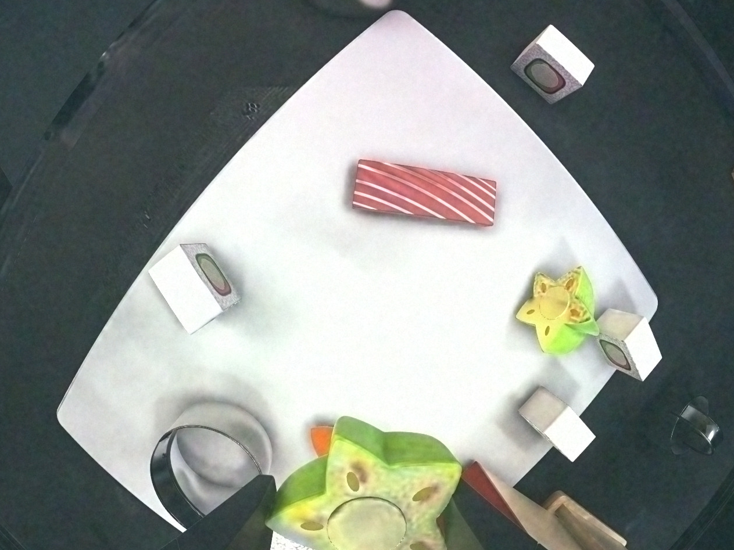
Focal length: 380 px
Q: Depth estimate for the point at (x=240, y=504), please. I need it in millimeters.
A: 70 millimeters
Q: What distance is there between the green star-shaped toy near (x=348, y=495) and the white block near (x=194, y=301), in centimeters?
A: 11 centimeters
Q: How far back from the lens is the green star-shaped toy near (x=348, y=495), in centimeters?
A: 8 centimeters
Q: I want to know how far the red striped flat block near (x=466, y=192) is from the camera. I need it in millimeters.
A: 188 millimeters
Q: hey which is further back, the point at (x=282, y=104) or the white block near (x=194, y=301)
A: the point at (x=282, y=104)
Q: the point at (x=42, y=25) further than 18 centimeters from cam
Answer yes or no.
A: yes
